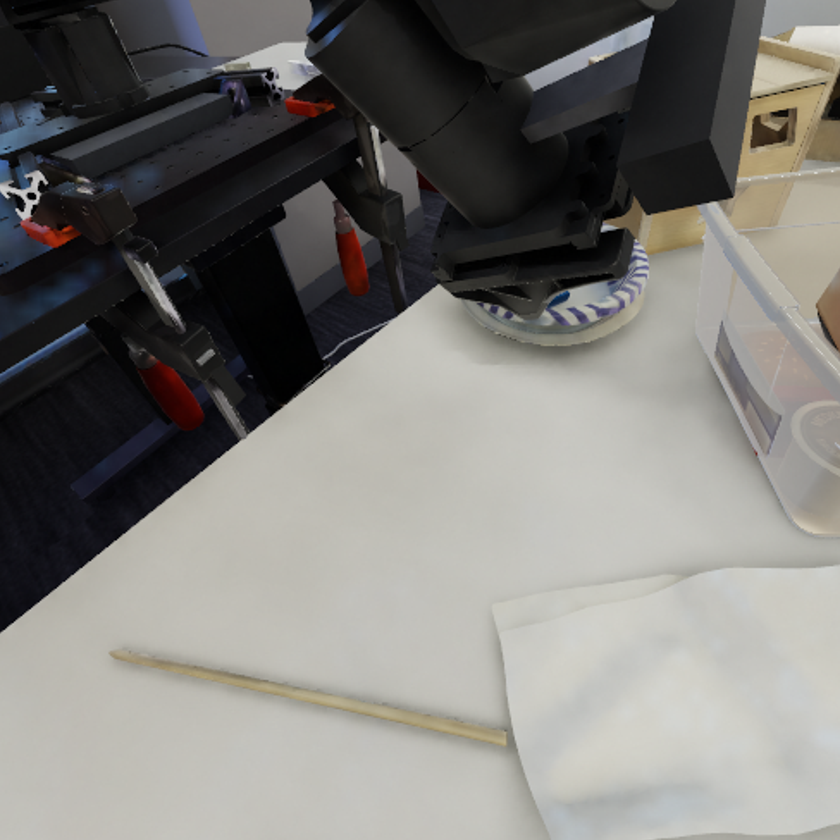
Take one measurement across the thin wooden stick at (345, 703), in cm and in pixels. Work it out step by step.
Actual size ≈ 20.9 cm
Endpoints: (110, 651), (507, 739)
Size in pixels = sqrt((507 - 110)^2 + (739 - 651)^2) = 407 px
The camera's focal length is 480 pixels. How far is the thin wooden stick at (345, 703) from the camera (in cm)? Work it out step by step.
Depth = focal length * actual size / size in pixels = 480 * 20.9 / 407 = 24.6 cm
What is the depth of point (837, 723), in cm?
18.3
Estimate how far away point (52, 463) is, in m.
1.401
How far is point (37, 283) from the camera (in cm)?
27.7
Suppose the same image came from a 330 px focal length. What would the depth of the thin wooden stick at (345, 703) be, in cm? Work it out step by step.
Depth = focal length * actual size / size in pixels = 330 * 20.9 / 407 = 16.9 cm
